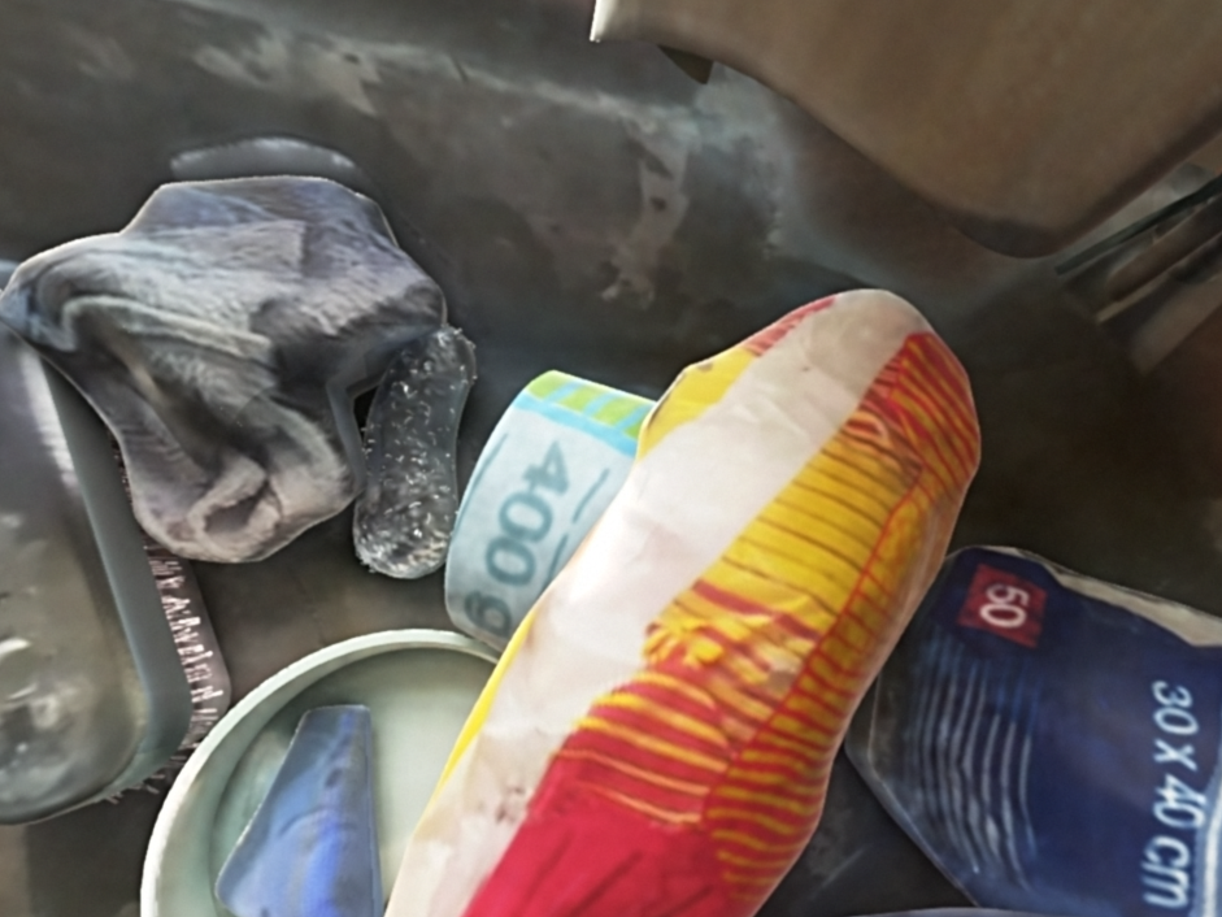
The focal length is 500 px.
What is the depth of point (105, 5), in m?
0.162
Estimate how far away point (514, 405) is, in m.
0.167
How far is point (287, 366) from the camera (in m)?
0.181
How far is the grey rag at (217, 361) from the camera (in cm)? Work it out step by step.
True size ≈ 12.5 cm
Endpoints: (114, 435), (393, 236)
Apparent size = √((393 − 114)² + (435 − 236)²) = 343 px
Distance from the camera = focal length × true size ÷ apparent size = 500 × 12.5 ÷ 343 = 18.2 cm
